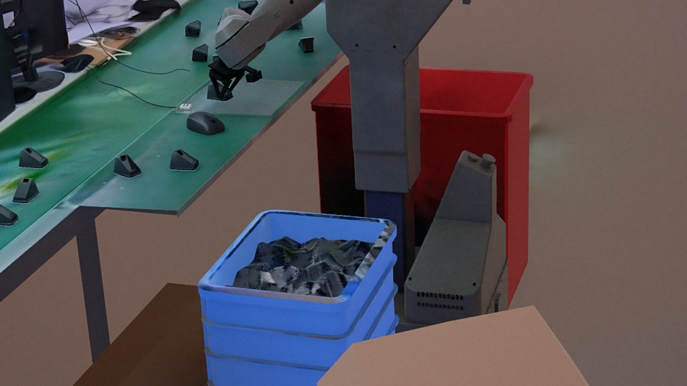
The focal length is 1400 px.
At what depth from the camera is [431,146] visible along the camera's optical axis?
428.6cm

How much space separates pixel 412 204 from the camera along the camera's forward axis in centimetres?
405.5

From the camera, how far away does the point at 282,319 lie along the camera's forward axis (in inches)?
118.59

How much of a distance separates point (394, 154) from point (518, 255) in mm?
876

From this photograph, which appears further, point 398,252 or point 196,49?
point 196,49

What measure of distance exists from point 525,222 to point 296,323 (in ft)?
5.91

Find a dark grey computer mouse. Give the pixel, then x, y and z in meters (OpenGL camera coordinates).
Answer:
(209, 124), at (-0.359, 0.183, -3.741)

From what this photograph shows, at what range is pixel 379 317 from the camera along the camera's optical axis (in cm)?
322.2

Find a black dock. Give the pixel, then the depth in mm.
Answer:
(180, 159), 3507 mm

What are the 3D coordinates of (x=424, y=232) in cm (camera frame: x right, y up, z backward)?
(25.5, -12.6, -441.0)

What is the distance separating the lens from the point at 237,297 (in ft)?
9.88

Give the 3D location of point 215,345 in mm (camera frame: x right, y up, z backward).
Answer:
(-283, -338, -3093)

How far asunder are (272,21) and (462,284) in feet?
3.13

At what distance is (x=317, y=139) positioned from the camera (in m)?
4.40

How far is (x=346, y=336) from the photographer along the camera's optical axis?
2989 millimetres

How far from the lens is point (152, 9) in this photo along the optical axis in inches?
187.99

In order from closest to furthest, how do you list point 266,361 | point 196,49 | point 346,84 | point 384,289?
point 266,361
point 384,289
point 196,49
point 346,84

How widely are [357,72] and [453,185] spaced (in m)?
0.42

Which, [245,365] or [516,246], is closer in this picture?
[245,365]
